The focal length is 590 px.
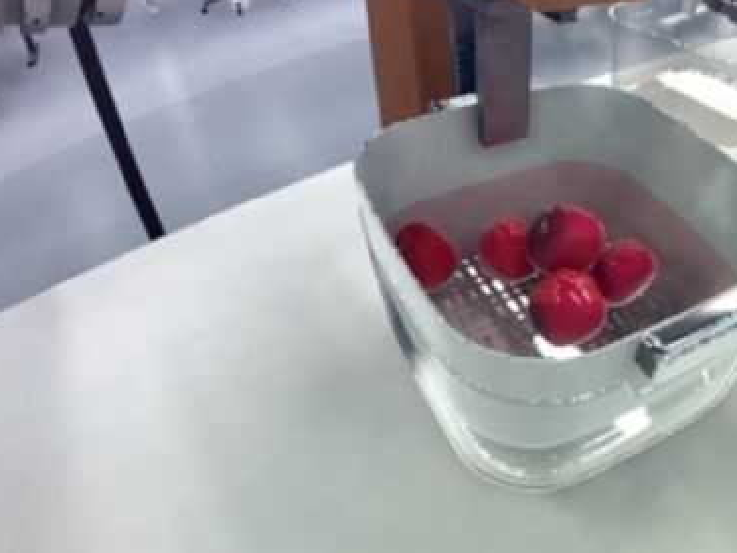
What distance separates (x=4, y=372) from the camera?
31.6 centimetres

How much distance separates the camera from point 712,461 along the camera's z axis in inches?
8.37

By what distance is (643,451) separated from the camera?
0.736ft

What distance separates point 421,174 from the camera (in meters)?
0.273

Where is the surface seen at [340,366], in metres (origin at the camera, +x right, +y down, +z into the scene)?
(-0.014, 0.044, 0.286)

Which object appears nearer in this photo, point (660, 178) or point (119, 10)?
point (660, 178)

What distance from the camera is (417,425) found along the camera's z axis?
10.03 inches

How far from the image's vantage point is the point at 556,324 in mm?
222

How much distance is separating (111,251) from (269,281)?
1.609 meters

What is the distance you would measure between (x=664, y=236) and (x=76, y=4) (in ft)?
1.101

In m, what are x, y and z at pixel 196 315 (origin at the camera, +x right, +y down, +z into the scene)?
(-0.098, 0.022, 0.328)

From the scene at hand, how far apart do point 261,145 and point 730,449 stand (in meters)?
2.047

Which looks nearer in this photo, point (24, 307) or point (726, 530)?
point (726, 530)

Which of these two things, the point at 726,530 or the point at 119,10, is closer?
the point at 726,530

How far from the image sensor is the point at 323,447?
0.832 ft

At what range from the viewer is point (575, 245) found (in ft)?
0.739

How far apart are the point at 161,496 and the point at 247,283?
138mm
